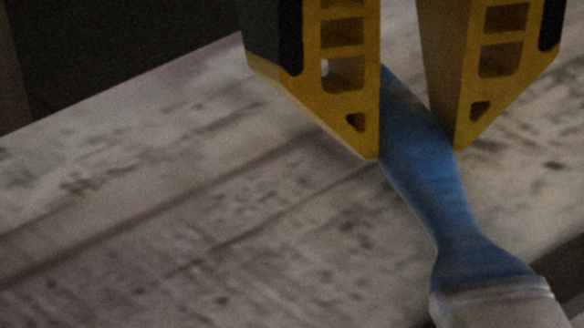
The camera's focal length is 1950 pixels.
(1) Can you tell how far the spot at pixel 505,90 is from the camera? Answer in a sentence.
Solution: The depth of the spot at pixel 505,90 is 491 millimetres.
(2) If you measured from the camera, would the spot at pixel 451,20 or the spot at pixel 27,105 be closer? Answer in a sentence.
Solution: When the spot at pixel 451,20 and the spot at pixel 27,105 are compared by distance to the camera, the closer is the spot at pixel 451,20.
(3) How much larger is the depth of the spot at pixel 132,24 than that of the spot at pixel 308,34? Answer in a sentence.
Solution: The range offset of the spot at pixel 132,24 beyond the spot at pixel 308,34 is 1259 millimetres.
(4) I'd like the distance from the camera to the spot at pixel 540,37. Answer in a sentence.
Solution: From where the picture was taken, the spot at pixel 540,37 is about 486 millimetres away.
